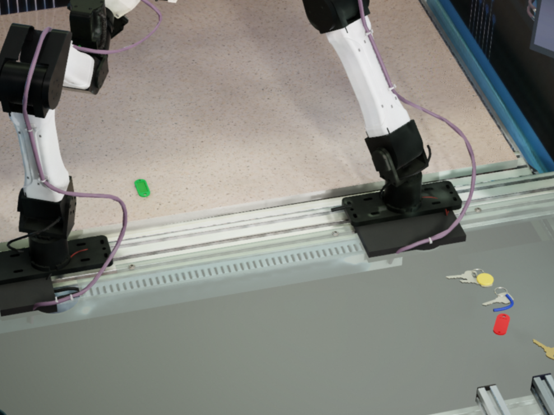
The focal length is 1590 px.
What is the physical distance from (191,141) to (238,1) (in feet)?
1.582

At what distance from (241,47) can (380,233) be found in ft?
2.050

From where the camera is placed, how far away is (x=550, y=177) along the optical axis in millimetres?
2851

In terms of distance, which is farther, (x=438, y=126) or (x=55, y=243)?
(x=438, y=126)

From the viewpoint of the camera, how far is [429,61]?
3.114 m

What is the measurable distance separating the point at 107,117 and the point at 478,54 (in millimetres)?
766

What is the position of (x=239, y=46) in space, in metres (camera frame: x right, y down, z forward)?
(-0.074, -0.317, 3.144)

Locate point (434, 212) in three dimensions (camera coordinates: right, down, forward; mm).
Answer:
(271, 9, 2732)

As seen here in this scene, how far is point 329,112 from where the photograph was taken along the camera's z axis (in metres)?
2.979

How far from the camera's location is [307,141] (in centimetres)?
291.0

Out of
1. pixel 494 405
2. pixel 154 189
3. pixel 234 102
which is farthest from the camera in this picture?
pixel 234 102

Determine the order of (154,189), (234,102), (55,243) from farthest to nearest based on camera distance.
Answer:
(234,102) → (154,189) → (55,243)

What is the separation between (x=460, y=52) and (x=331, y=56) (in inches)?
12.62

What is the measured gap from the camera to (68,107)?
298.1 centimetres

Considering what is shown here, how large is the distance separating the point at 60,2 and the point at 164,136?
1.626 feet

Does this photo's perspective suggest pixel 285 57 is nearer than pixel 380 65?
No

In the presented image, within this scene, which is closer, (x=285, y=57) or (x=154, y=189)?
(x=154, y=189)

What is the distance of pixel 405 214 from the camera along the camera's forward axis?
2.717m

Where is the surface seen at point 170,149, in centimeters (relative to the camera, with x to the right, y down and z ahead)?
(-19.4, -10.6, 288.7)

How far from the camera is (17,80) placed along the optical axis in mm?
2338

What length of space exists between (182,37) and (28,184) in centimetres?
75.8

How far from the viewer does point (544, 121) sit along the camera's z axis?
290.8cm

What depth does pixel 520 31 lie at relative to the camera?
295.4cm
